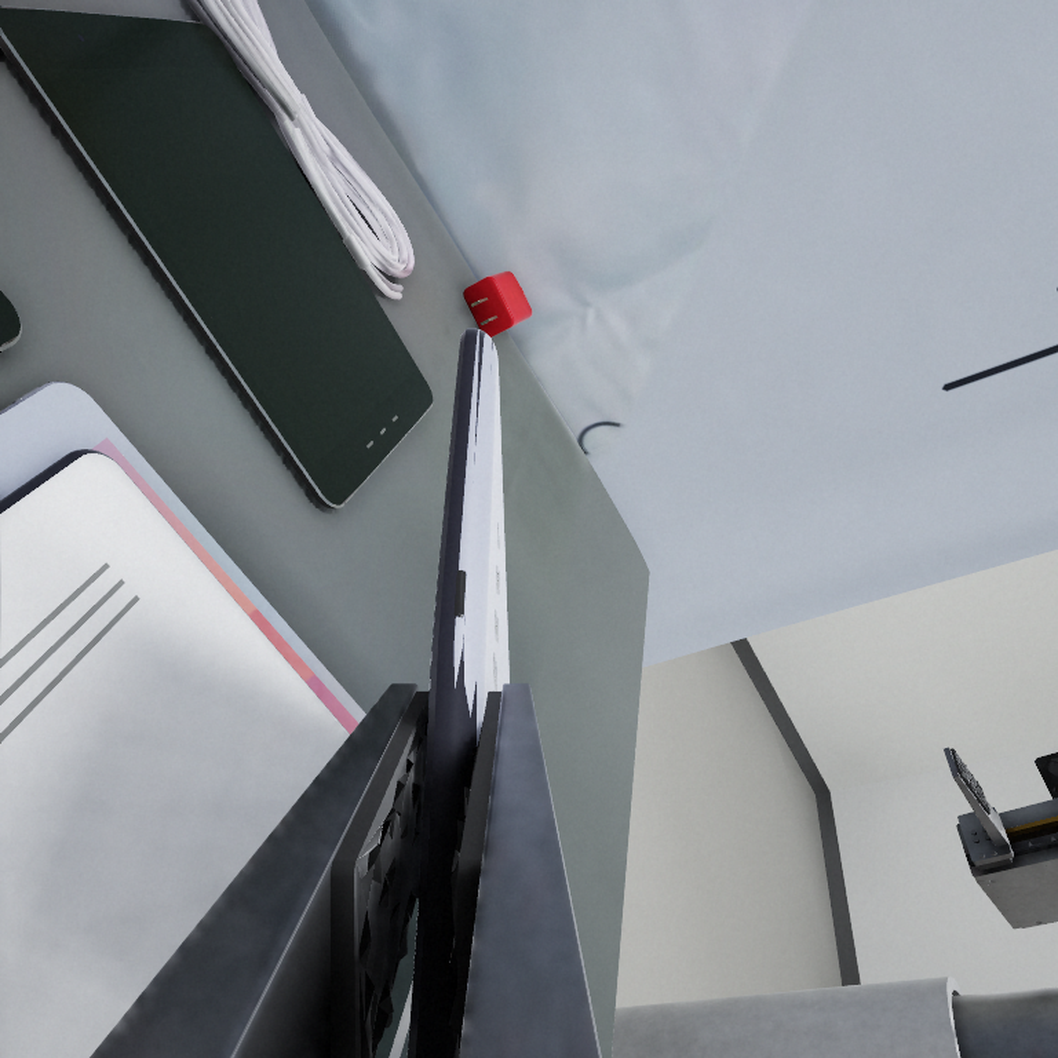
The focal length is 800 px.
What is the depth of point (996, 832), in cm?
56.5
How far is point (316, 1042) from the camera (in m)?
0.061
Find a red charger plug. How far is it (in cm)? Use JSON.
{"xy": [500, 291], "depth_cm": 52.8}
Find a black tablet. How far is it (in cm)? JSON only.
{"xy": [138, 83], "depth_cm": 31.1}
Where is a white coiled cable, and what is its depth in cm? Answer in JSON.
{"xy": [329, 182], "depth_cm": 41.9}
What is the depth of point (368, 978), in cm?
6.9
